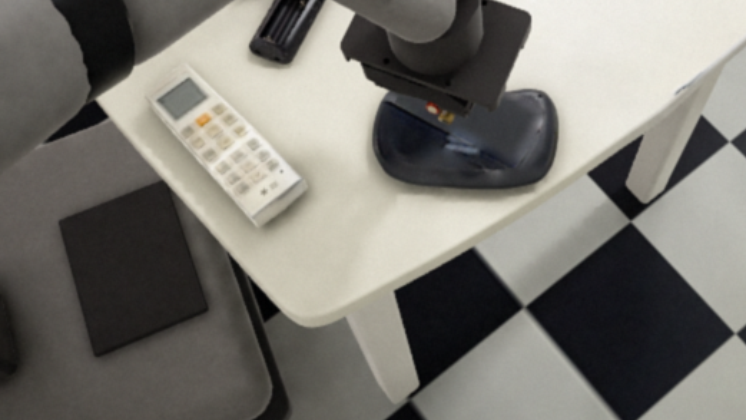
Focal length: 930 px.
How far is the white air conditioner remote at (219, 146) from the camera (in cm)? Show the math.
Actual size ≈ 4.4 cm
Endpoints: (201, 163), (247, 122)
Apparent size = √((247 − 201)² + (163 − 122)²) = 62 px
Distance = focal length × actual size ÷ apparent size = 930 × 4.4 ÷ 62 = 66.0 cm
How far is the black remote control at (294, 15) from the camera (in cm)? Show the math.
Actual size ≈ 3.7 cm
Endpoints: (272, 3), (312, 26)
Apparent size = √((312 − 272)² + (26 − 3)²) = 46 px
Distance = focal length × actual size ÷ apparent size = 930 × 3.7 ÷ 46 = 74.8 cm
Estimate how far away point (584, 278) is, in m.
1.416
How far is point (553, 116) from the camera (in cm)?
69.8
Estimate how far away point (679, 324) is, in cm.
138.4
